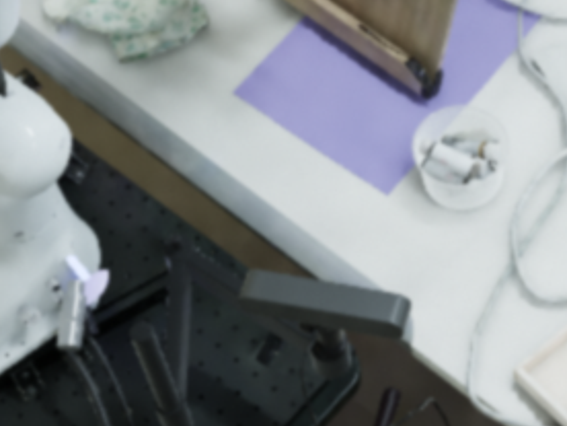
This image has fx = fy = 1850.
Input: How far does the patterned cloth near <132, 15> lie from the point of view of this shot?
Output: 2.45m
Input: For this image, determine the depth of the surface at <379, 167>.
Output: 2.32m
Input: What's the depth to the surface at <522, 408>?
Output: 2.14m
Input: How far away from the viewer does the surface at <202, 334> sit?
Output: 2.20m
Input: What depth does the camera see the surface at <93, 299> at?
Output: 2.16m
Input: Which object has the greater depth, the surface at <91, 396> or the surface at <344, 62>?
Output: the surface at <344, 62>
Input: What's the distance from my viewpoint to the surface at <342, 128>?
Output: 2.36m
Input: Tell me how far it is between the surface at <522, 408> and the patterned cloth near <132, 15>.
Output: 0.75m
